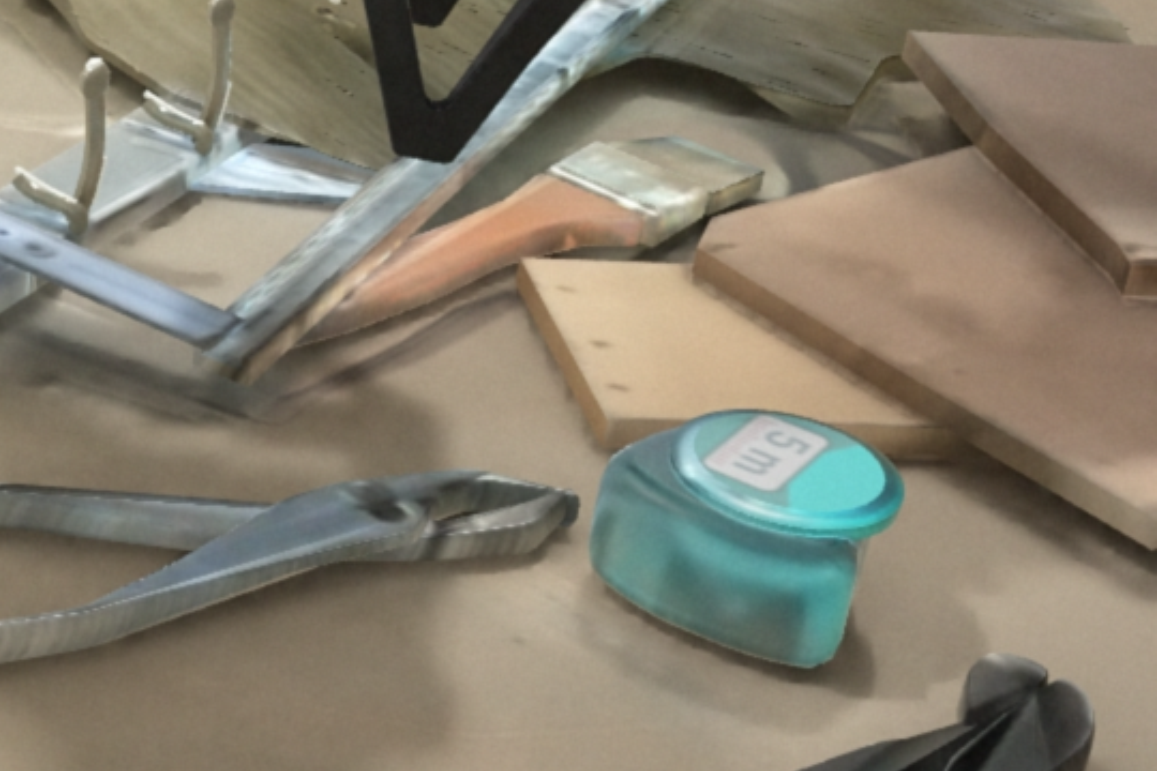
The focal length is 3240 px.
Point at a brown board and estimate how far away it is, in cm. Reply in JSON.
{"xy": [969, 266], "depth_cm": 91.0}
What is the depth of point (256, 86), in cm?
95.2
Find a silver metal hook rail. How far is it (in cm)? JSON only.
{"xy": [84, 193], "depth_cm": 86.2}
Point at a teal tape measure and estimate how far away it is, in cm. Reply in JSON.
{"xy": [688, 504], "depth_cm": 73.3}
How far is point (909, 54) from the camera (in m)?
1.041
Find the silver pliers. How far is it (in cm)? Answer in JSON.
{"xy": [219, 566], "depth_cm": 72.3}
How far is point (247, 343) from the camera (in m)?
0.817
